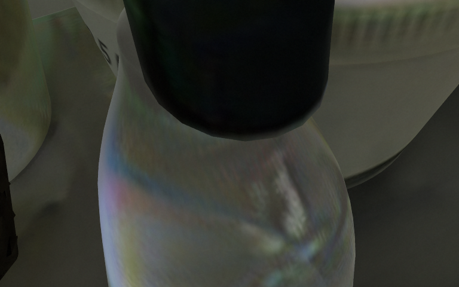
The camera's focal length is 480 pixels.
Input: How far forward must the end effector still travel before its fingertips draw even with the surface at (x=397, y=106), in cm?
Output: 9.0 centimetres.
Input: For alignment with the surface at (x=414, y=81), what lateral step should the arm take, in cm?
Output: 5.6 centimetres to the right.
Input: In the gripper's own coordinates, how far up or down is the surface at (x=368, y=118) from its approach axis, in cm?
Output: 1.2 centimetres down.
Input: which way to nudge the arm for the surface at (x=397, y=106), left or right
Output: Right.
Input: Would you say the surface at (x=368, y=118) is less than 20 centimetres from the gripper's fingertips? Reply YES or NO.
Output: YES.
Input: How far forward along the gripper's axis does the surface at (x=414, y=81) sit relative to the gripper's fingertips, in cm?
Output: 8.0 centimetres.
